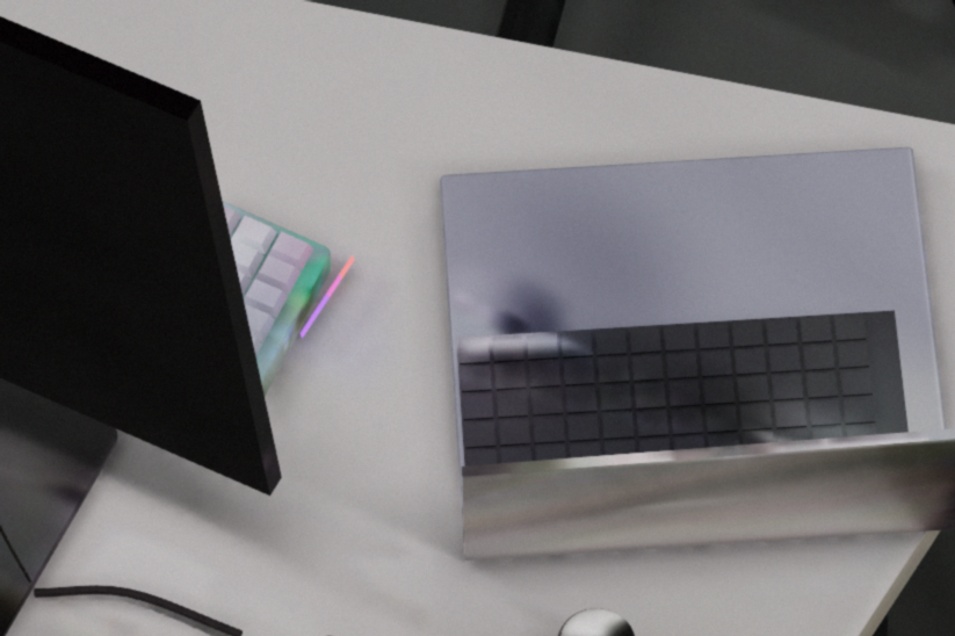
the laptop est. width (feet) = 0.8
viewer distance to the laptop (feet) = 9.8
